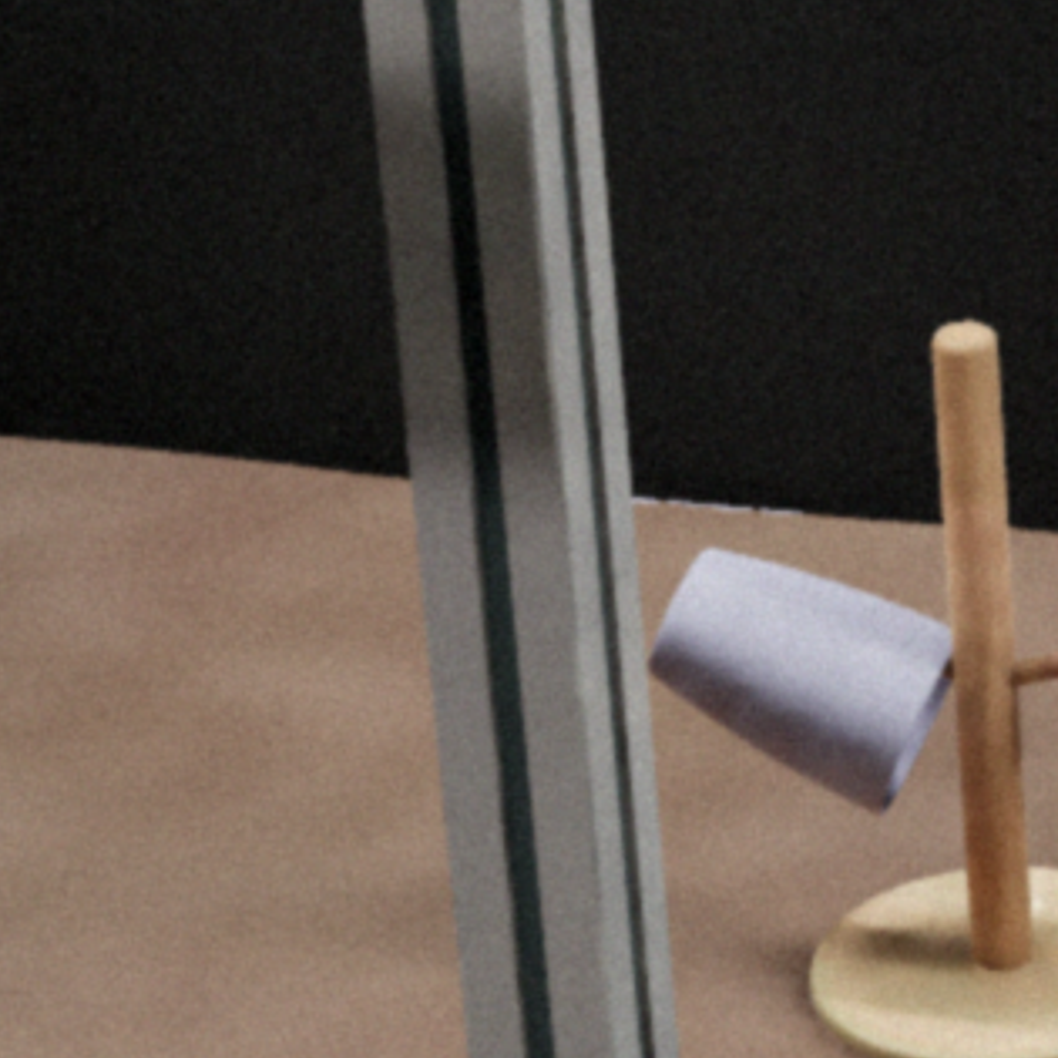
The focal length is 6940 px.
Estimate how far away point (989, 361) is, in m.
2.58
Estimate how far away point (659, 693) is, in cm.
292.4
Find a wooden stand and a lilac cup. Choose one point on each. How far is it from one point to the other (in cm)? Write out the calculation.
Wooden stand: at (1036, 938), depth ≈ 270.8 cm
Lilac cup: at (811, 686), depth ≈ 263.3 cm
Gap in the image plane ≈ 13.4 cm
Depth gap = 270.8 - 263.3 = 7.5 cm
Total distance = √(gap in the image plane² + depth gap²) = √(13.4² + 7.5²) = 15.4 cm
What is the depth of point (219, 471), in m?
3.13
